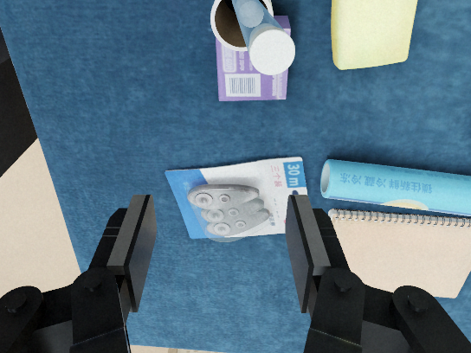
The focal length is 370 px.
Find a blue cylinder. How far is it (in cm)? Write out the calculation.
Pixel: (435, 199)
Endpoints: (410, 208), (415, 169)
Apparent span = sqrt((415 - 410)^2 + (208 - 169)^2) = 39 px
Physical span ≈ 4.5 cm
Depth = focal length * physical span / apparent span = 370 * 4.5 / 39 = 42.7 cm
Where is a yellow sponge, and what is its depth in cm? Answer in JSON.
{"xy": [383, 19], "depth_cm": 32.1}
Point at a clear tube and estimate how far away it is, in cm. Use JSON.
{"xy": [250, 20], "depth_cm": 19.9}
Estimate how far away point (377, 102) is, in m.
0.401
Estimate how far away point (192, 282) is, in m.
0.596
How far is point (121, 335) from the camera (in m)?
0.085
